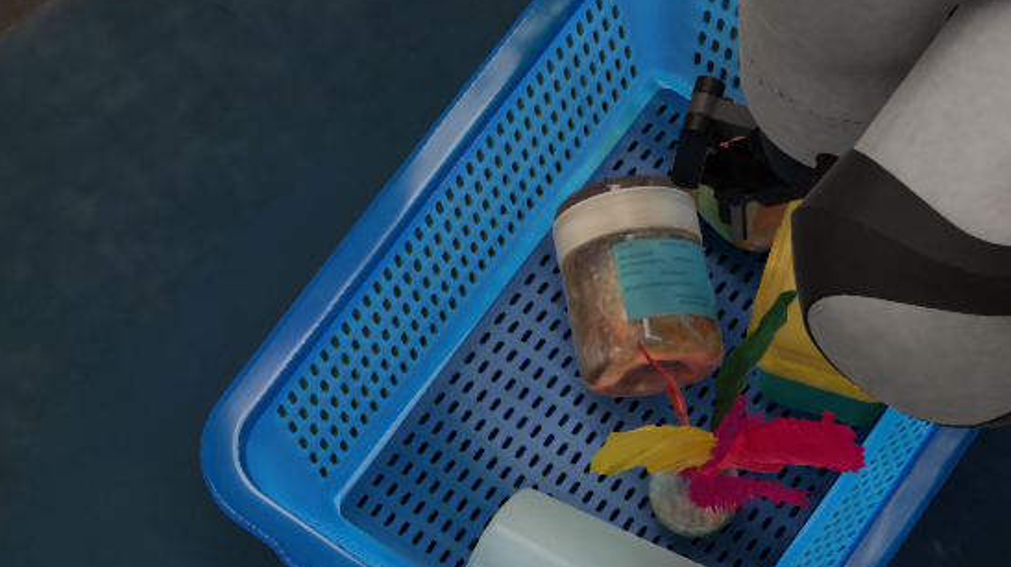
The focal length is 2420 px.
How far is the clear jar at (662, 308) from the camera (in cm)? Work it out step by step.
True span ≈ 6.5 cm
Endpoints: (571, 326), (713, 298)
Span in the image = √((713 - 571)² + (326 - 298)²) = 145 px
Distance from the camera = focal length · true span / span in the image = 2420 · 6.5 / 145 = 108.5 cm
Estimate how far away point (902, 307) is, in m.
0.708
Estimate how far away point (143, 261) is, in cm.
116.2
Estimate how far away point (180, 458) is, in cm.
112.9
